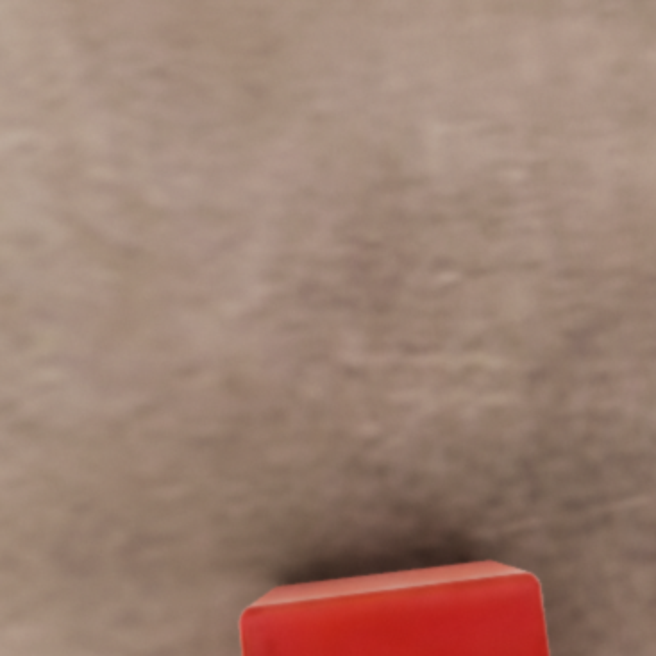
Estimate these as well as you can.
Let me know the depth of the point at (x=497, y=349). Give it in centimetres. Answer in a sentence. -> From the lens, the point at (x=497, y=349) is about 14.1 cm away.
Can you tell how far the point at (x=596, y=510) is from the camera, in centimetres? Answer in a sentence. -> In this image, the depth of the point at (x=596, y=510) is roughly 13.5 cm.
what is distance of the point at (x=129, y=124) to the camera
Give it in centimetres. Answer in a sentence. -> Relative to the camera, the point at (x=129, y=124) sits at a depth of 15.2 cm.
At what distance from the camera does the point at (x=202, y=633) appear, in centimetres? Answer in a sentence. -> The distance from the camera to the point at (x=202, y=633) is 13.4 cm.
